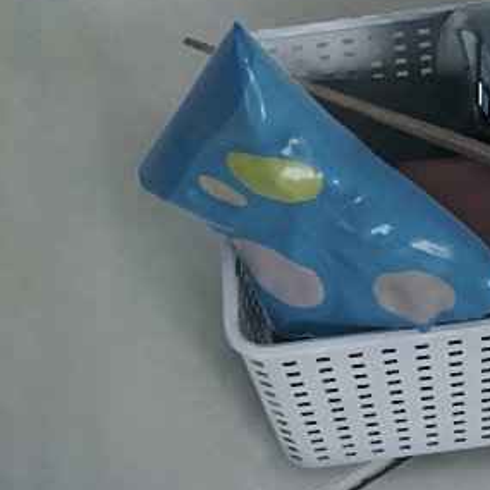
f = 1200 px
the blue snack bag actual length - 0.11 metres
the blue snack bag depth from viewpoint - 0.39 metres
